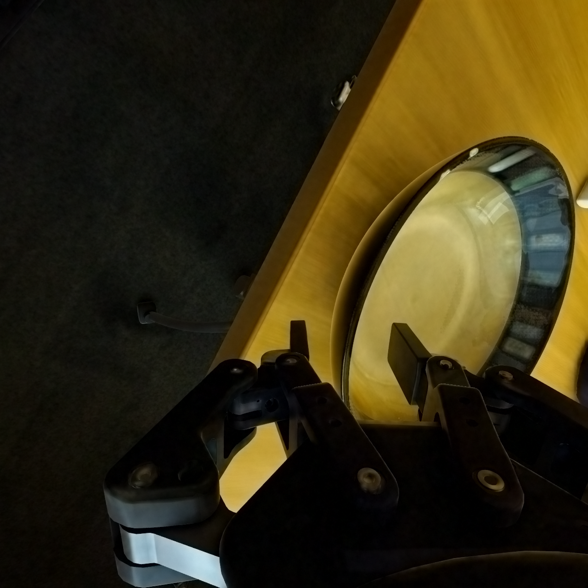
- Which way should I jog the tool to line it up with the spot at (x=485, y=65), left or right?
= right
- Which way should I jog the tool to line it up with the spot at (x=404, y=318), left or right?
= right
- Which way should I jog the tool to line it up with the spot at (x=521, y=85), left or right?
= right
- remaining TCP advance to the spot at (x=521, y=85)? Give it in mm. Just the number.
= 131
- Which way in the onboard image, up or down, gets the tool pointing at the spot at (x=521, y=85)?
= up
- How far does the hand need to go straight ahead to be even with the spot at (x=485, y=65)? Give it in mm. Just the number.
= 108
